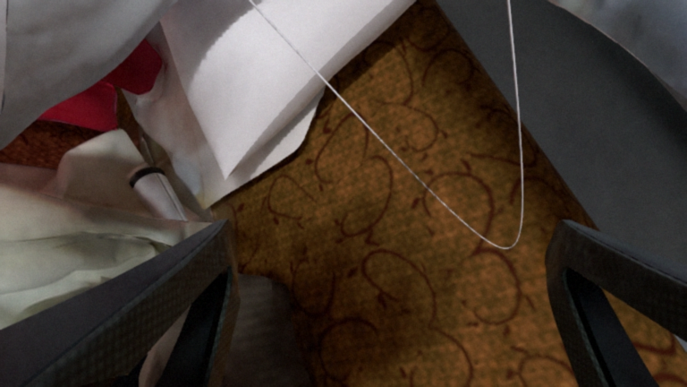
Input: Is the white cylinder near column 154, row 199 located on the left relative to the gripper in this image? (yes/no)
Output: yes
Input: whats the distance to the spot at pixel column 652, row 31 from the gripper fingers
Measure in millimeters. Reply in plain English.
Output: The distance separating the spot at pixel column 652, row 31 from the fingertips is 116 mm.
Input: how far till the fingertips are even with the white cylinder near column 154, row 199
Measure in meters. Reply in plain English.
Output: To be level with the white cylinder near column 154, row 199, the gripper must still advance 0.305 m.
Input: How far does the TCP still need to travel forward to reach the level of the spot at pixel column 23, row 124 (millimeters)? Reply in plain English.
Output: Depth-wise, along the approach, the spot at pixel column 23, row 124 lies in front of the fingers by 141 mm.
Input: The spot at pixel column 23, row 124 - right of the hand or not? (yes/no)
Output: no
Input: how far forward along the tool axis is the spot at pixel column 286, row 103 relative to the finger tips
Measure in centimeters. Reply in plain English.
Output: The forward offset of the spot at pixel column 286, row 103 from the gripper's fingertips along the gripper's pointing direction is 22.3 cm.
